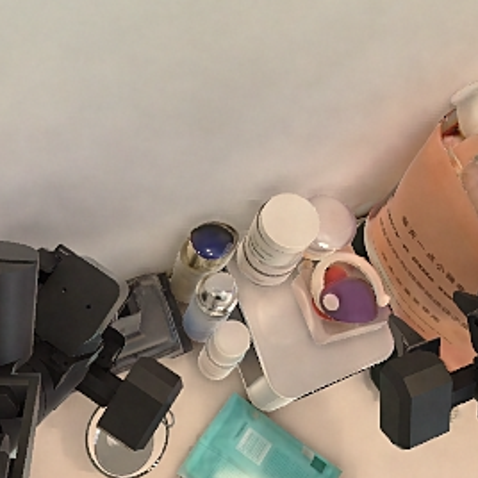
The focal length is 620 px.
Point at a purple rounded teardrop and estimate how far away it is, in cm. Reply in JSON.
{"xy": [336, 302], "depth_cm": 65.2}
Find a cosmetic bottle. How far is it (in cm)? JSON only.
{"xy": [211, 300], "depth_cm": 63.8}
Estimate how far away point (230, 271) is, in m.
0.690
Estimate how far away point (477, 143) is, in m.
0.587
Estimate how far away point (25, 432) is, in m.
0.315
